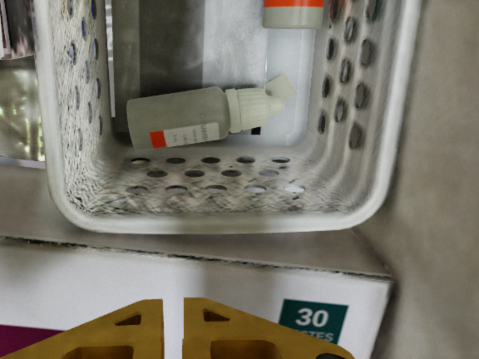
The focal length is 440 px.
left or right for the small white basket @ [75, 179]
Left.
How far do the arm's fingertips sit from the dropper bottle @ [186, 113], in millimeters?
Roughly 108 millimeters.
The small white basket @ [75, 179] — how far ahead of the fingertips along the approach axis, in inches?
Roughly 3.2 inches.
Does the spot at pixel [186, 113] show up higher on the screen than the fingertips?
Yes.
